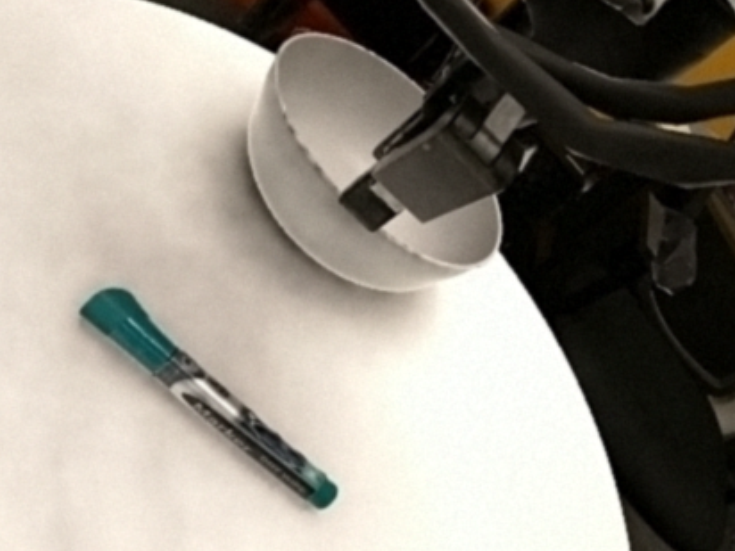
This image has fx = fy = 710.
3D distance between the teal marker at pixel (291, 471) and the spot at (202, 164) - 7.1in
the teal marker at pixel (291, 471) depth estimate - 11.6in
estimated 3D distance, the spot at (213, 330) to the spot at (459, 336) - 7.5in
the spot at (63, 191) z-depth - 12.1in
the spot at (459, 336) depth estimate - 18.3in
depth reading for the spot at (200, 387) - 11.2in
